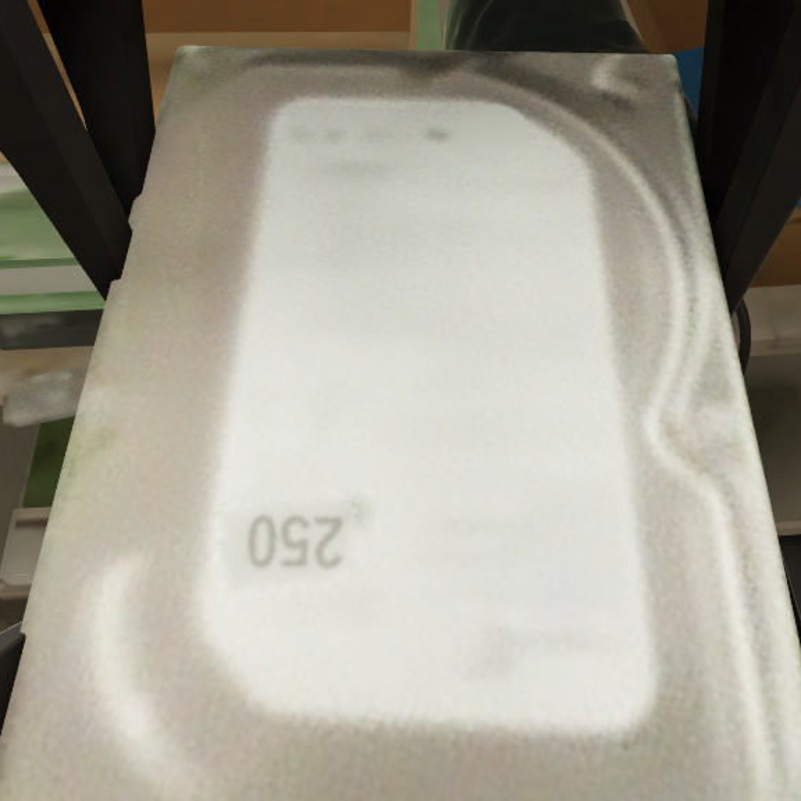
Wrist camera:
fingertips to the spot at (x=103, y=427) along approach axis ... 1.7 cm
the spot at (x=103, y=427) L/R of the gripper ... left
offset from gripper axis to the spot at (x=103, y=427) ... 4.7 cm left and 2.4 cm up
